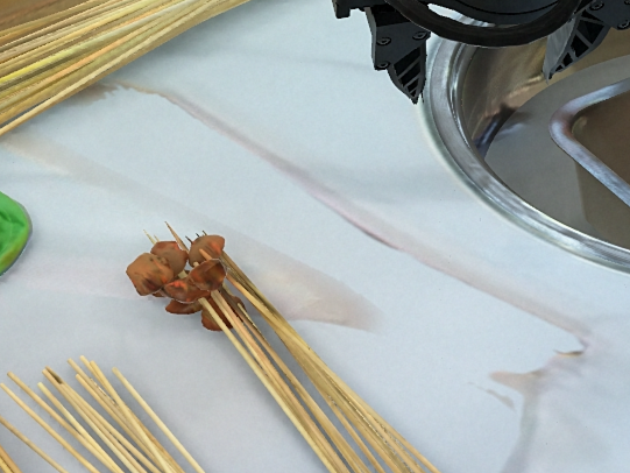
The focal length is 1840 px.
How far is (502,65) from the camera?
121.9 centimetres

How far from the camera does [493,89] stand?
3.988 feet

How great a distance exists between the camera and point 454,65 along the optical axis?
1150 mm

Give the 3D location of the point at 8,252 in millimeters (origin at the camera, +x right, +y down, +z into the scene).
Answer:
(-169, 9, 1010)

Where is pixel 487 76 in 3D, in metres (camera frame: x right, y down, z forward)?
(0.112, -0.104, 1.202)

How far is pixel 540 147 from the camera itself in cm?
120.3

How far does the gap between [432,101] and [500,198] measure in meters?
0.106

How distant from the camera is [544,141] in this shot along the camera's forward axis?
120.8cm

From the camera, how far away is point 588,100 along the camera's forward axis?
111.7cm

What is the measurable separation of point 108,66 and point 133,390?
30.1 centimetres

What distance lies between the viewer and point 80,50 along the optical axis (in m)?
1.137

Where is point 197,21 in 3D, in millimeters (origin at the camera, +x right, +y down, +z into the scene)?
(-77, -140, 1197)

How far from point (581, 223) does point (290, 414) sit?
1.028 ft

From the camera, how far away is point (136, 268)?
0.957 meters

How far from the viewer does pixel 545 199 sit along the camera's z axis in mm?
1158

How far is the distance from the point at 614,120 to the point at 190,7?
27.8 cm

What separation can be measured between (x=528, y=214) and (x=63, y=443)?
292 millimetres

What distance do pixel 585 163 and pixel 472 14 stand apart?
1.161 feet
